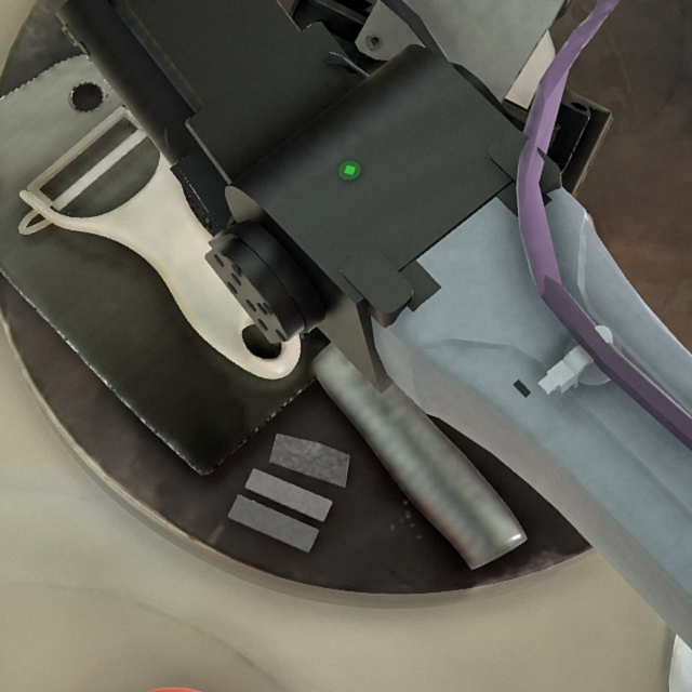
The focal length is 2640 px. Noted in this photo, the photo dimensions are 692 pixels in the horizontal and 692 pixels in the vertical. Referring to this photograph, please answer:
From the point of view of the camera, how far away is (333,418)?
100.1 cm

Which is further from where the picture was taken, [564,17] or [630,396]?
[564,17]

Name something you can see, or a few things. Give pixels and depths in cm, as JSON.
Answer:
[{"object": "grey vegetable slice", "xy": [263, 522], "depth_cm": 98.8}, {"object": "cream peeler", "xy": [207, 303], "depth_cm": 99.2}]

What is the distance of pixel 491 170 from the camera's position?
705 millimetres

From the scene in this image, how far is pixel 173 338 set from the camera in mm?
1002

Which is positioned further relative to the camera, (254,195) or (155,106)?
(155,106)

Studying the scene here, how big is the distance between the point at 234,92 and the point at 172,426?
0.840 ft

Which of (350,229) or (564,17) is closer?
(350,229)

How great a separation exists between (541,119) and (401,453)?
11.44 inches

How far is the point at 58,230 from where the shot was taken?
101.3cm

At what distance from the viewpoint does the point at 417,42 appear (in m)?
0.86

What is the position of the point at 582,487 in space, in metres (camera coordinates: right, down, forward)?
(0.060, 0.036, 0.671)

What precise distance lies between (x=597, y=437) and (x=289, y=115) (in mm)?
154

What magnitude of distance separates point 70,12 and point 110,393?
246 millimetres

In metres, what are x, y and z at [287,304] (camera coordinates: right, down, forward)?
(-0.016, -0.011, 0.717)

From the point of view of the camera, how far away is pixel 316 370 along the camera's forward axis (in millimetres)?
997

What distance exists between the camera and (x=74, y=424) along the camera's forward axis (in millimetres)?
997

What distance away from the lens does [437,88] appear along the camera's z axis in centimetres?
71.8
